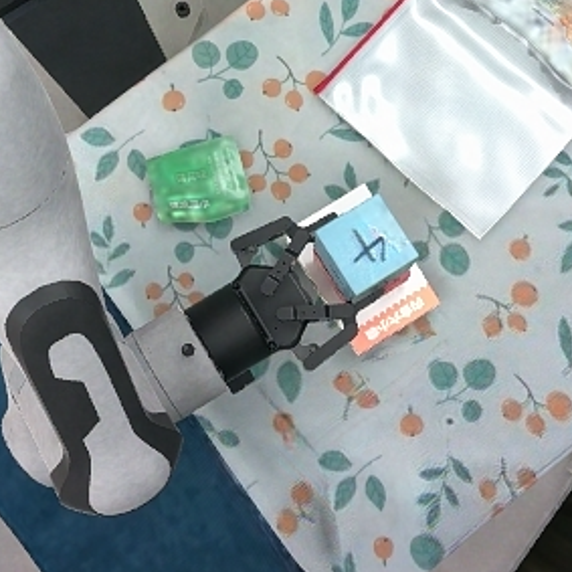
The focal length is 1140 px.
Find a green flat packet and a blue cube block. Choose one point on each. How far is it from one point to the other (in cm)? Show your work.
Green flat packet: pixel (188, 172), depth ≈ 120.5 cm
Blue cube block: pixel (358, 239), depth ≈ 101.6 cm
Gap across the image ≈ 19.5 cm
Depth gap = 120.5 - 101.6 = 18.9 cm
Distance = √(gap across the image² + depth gap²) = √(19.5² + 18.9²) = 27.2 cm
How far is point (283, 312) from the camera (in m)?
1.006
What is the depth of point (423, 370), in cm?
119.4
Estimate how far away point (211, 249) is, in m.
1.203
